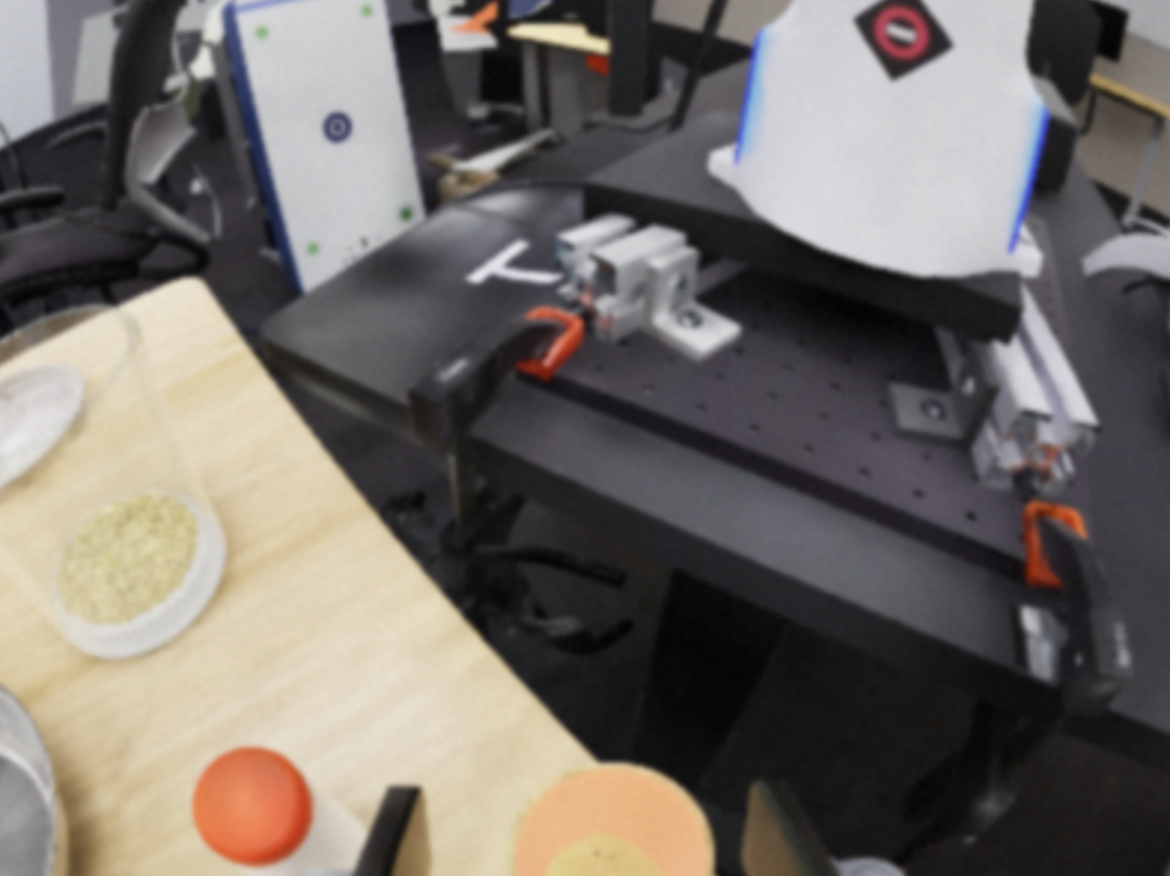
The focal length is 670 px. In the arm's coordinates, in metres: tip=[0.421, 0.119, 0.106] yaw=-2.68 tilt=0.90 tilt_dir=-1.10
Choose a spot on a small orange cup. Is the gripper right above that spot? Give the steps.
Small orange cup: at (540, 832)
Where the gripper would land: (583, 851)
Gap right in the image ~ -0.011 m
Gap up in the image ~ -0.001 m
Image right, in the arm's axes = (cos(yaw), sin(yaw)) = (cos(-2.68), sin(-2.68)) = (-0.895, -0.445)
Image up, in the arm's axes = (-sin(yaw), cos(yaw)) = (0.445, -0.895)
Move = gap right * image right + gap up * image up = -0.011 * (-0.895, -0.445) + (-0.001) * (0.445, -0.895) = (0.009, 0.006) m
New position = tip + move = (0.421, 0.119) + (0.009, 0.006) = (0.430, 0.125) m
Length of the move = sqrt(0.009**2 + 0.006**2) = 0.011 m
Lined up (within 0.02 m)? 0.011 < 0.02, so yes
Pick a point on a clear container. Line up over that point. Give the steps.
Clear container: at (132, 516)
Where the gripper would land: (583, 851)
Gap right in the image ~ -0.136 m
Gap up in the image ~ 0.072 m
Image right, in the arm's axes = (cos(yaw), sin(yaw)) = (cos(-2.68), sin(-2.68)) = (-0.895, -0.445)
Image up, in the arm's axes = (-sin(yaw), cos(yaw)) = (0.445, -0.895)
Move = gap right * image right + gap up * image up = -0.136 * (-0.895, -0.445) + 0.072 * (0.445, -0.895) = (0.154, -0.004) m
New position = tip + move = (0.421, 0.119) + (0.154, -0.004) = (0.575, 0.115) m
Length of the move = sqrt(0.154**2 + (-0.004)**2) = 0.154 m
Already lined up (within 0.02 m)? 0.154 >= 0.02, so no
